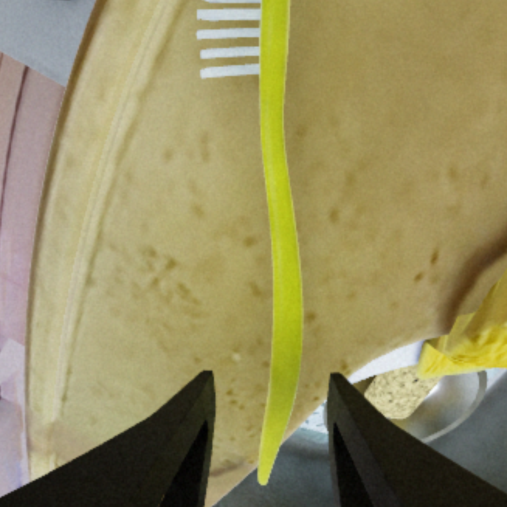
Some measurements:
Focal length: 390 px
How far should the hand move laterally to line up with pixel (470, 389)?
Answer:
8 in right
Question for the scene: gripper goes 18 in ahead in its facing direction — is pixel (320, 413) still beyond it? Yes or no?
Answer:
No
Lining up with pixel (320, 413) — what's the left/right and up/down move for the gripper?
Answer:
2 in right; 11 in down
